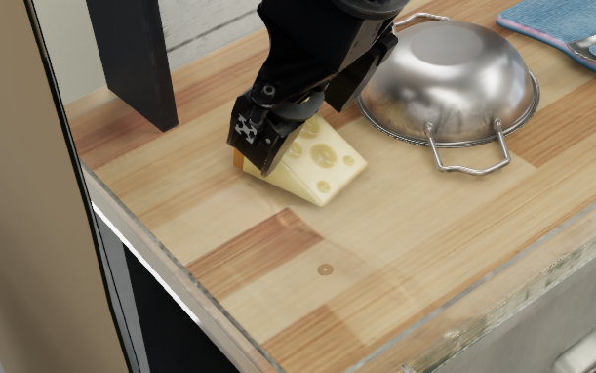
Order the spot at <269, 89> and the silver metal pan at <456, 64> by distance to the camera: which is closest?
the spot at <269, 89>
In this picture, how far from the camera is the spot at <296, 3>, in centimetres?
40.5 centimetres
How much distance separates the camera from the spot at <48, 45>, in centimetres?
114.1 centimetres
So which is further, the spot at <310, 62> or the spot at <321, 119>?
the spot at <321, 119>
